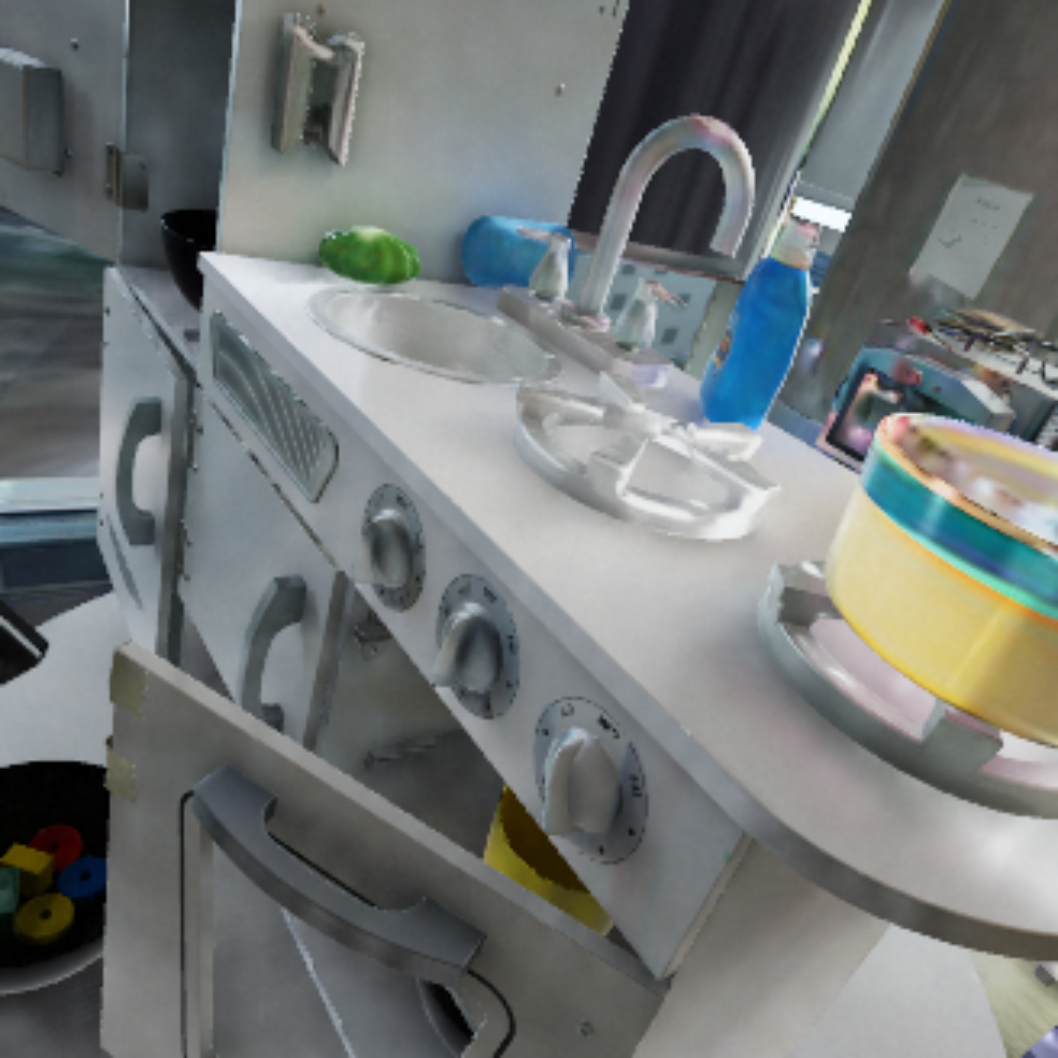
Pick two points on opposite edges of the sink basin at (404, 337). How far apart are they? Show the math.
Actual size ≈ 16.2 cm
Edge pixels: (307, 305), (563, 369)
Size in pixels = sqrt((563 - 307)^2 + (369 - 305)^2) = 264 px
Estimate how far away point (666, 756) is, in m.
0.258
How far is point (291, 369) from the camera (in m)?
0.448
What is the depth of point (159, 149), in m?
0.702
